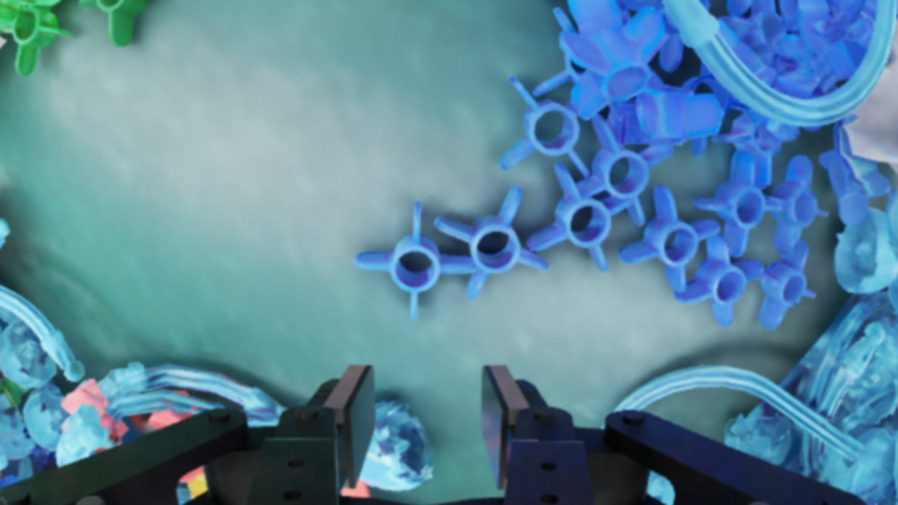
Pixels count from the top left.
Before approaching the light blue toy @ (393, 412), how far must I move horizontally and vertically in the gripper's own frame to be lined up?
2.0 cm to the left, then 5.0 cm down.
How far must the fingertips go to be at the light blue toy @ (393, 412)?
12.0 cm.
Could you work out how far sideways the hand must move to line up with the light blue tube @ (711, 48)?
9.8 cm to the right.
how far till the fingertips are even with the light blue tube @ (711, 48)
0.5 cm.
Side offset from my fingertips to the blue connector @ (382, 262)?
2.1 cm to the left.
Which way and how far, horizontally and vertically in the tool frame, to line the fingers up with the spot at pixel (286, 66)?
6.7 cm to the left, then 12.5 cm up.
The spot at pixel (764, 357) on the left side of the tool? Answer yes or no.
No.
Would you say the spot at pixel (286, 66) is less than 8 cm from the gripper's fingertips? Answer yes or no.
No.
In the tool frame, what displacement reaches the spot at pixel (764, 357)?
21.6 cm to the right, then 3.4 cm down, then 10.9 cm forward.
